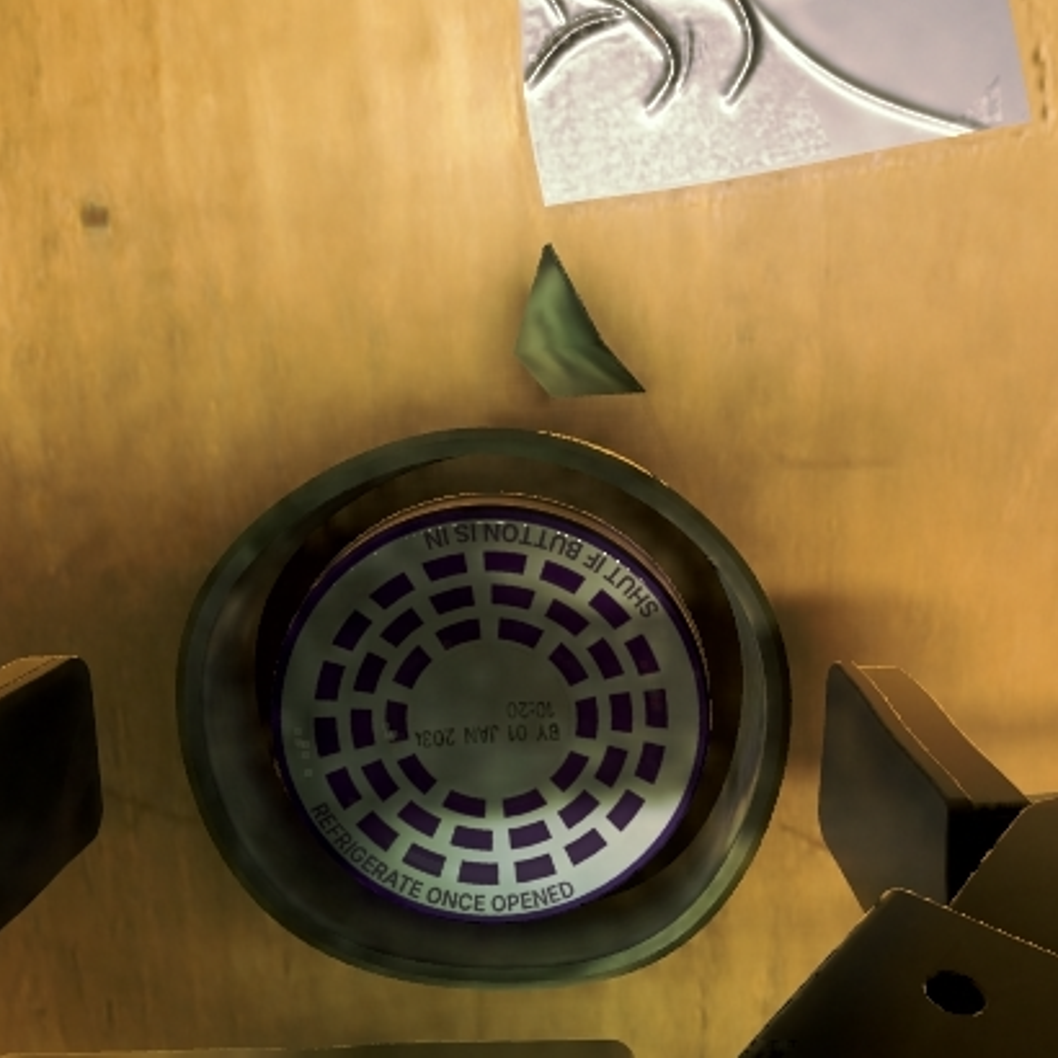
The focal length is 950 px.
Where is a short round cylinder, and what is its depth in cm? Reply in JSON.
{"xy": [403, 935], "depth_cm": 13.9}
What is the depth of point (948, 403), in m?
0.142
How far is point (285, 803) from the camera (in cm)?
14.8
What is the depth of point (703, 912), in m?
0.131
